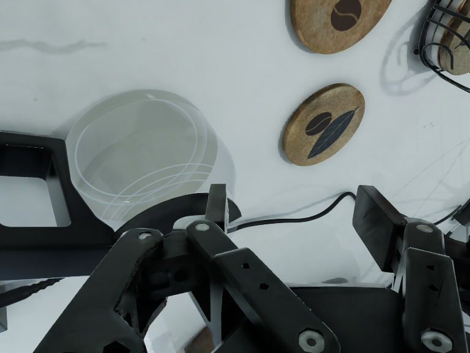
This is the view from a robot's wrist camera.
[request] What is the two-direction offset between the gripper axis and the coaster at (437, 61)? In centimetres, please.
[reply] right 17.8 cm, up 4.6 cm
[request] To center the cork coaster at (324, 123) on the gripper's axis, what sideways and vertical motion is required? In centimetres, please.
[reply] right 6.9 cm, down 1.2 cm
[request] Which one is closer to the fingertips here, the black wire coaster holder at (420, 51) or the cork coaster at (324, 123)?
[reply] the cork coaster
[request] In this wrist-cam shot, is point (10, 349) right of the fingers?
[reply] no
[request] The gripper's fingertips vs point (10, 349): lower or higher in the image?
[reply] higher
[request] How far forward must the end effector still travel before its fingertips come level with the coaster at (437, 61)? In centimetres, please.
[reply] around 20.6 cm
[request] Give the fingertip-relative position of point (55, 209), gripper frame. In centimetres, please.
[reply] left 13.1 cm, down 2.3 cm, forward 3.6 cm
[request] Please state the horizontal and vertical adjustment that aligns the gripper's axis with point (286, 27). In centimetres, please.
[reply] right 1.7 cm, up 7.7 cm
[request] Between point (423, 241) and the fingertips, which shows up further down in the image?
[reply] point (423, 241)
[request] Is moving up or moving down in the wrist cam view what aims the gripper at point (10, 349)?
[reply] down
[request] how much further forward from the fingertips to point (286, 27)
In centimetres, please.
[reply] around 14.2 cm
